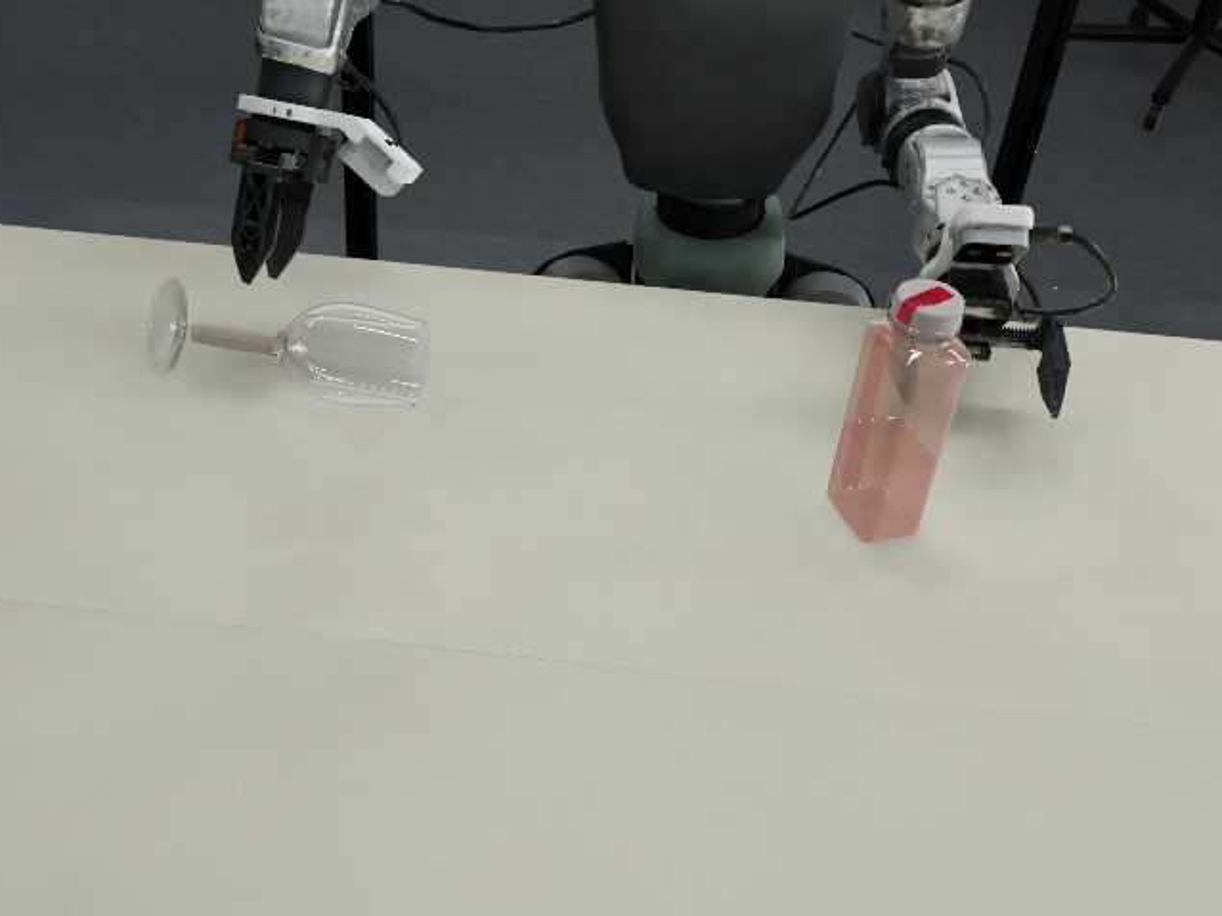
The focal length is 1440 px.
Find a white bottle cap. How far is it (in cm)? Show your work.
Pixel: (928, 301)
Edges: (893, 297), (961, 314)
Span in pixels = sqrt((961 - 893)^2 + (314 - 297)^2) = 70 px
True span: about 3.8 cm
Distance from the camera = focal length * true span / span in pixels = 1440 * 3.8 / 70 = 78.2 cm
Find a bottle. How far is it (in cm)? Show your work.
Pixel: (882, 458)
Edges: (845, 416), (944, 441)
Span in pixels = sqrt((944 - 845)^2 + (441 - 416)^2) = 102 px
True span: about 6.2 cm
Distance from the camera = focal length * true span / span in pixels = 1440 * 6.2 / 102 = 87.5 cm
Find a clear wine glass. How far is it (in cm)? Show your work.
Pixel: (377, 373)
Edges: (147, 325), (427, 365)
Span in pixels = sqrt((427 - 147)^2 + (365 - 325)^2) = 283 px
True span: about 18.8 cm
Distance from the camera = focal length * true span / span in pixels = 1440 * 18.8 / 283 = 95.7 cm
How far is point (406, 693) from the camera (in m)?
0.777
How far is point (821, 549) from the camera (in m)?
0.883
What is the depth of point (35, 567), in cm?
84.0
